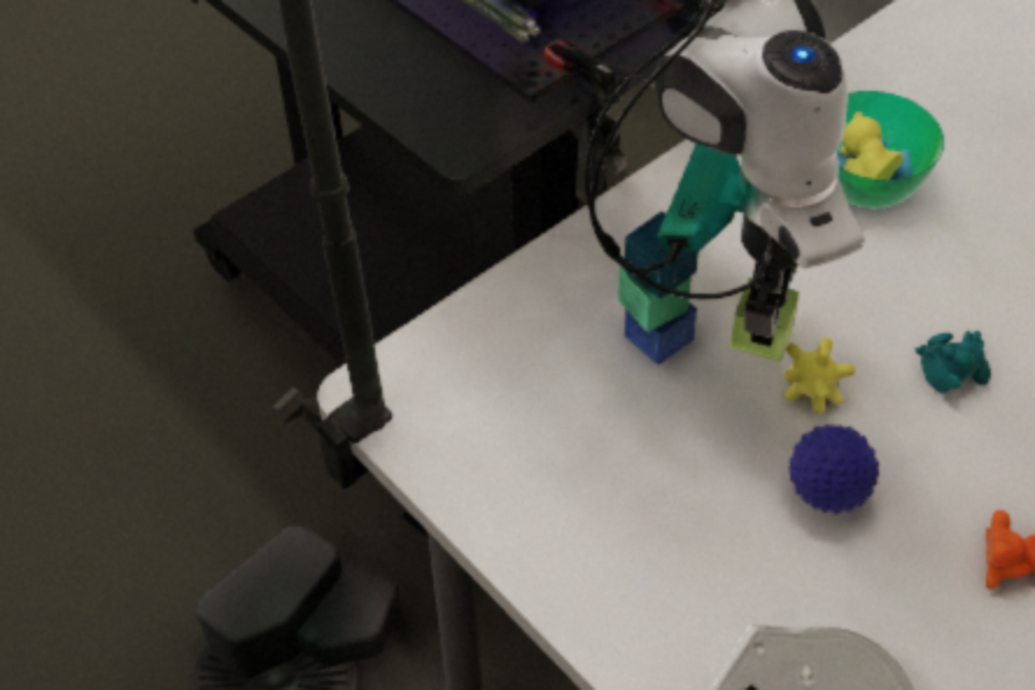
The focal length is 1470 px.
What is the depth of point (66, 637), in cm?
212.9
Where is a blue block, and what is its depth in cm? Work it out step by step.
Pixel: (658, 343)
Opposite edges: (625, 338), (694, 333)
Size in pixels = sqrt((694 - 625)^2 + (338 - 333)^2) = 69 px
Actual size ≈ 7.4 cm
Depth = focal length * actual size / size in pixels = 1470 * 7.4 / 69 = 157.7 cm
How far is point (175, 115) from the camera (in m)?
2.917
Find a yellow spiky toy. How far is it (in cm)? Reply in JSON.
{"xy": [817, 376], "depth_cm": 148.8}
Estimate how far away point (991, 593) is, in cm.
136.9
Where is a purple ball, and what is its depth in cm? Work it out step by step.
Pixel: (831, 474)
Opposite edges: (788, 469), (878, 469)
Size in pixels = 878 - 788 = 90 px
Actual size ≈ 8.4 cm
Depth = focal length * actual size / size in pixels = 1470 * 8.4 / 90 = 137.2 cm
